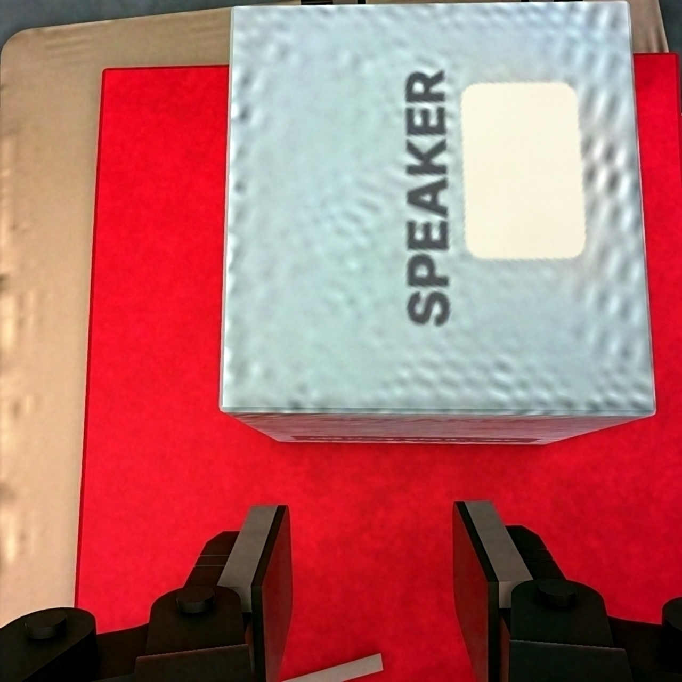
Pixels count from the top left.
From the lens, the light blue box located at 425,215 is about 13 centimeters away.
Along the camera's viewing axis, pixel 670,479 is 20 centimeters out.
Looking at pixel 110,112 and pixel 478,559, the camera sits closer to pixel 478,559.
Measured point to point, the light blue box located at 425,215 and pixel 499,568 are 6 centimeters apart.
